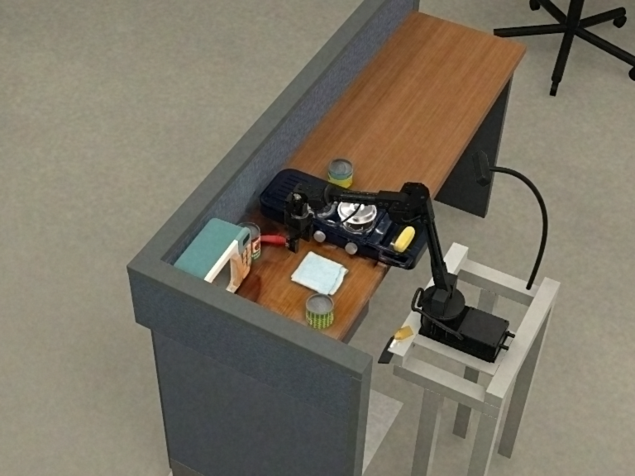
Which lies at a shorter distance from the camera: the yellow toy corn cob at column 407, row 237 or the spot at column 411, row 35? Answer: the yellow toy corn cob at column 407, row 237
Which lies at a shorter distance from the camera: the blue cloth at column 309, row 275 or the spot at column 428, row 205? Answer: the spot at column 428, row 205
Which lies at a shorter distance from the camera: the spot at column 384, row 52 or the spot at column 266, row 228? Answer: the spot at column 266, row 228
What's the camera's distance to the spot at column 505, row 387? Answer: 2.41 metres
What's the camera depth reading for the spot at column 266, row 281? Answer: 2.62 metres
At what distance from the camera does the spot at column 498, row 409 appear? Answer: 2.43 metres
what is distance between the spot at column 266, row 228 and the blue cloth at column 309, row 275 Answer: 0.20 metres
